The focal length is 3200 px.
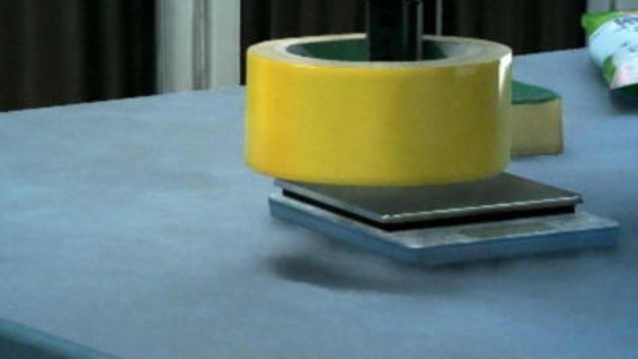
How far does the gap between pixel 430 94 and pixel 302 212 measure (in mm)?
150

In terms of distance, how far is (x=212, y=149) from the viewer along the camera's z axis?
1549 millimetres

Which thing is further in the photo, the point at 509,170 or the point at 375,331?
the point at 509,170

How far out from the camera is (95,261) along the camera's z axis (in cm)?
129.1

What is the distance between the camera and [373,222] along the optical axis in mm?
1318

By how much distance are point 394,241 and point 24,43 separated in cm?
52.8

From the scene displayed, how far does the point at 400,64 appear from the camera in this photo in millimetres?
1229

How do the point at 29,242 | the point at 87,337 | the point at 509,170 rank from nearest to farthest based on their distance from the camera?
the point at 87,337
the point at 29,242
the point at 509,170

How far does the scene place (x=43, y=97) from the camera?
5.867 feet

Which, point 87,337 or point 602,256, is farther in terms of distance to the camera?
point 602,256

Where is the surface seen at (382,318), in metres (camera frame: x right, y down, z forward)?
(0.024, 0.052, 1.198)

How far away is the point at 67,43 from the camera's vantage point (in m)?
1.794

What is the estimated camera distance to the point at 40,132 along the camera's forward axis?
5.222 ft

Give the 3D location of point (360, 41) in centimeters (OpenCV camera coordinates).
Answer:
(1.7, -5.6, 130.6)

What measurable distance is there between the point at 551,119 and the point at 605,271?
10.37 inches

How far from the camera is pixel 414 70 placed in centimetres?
121.9

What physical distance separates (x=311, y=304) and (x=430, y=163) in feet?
0.232

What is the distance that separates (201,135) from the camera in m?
1.588

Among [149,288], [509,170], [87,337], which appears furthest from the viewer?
[509,170]

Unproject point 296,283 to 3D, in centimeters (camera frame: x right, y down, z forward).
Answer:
(-0.9, 4.1, 125.5)

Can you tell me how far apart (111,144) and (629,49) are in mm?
310

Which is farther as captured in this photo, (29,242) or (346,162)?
(29,242)

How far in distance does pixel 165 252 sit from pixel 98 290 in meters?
0.076
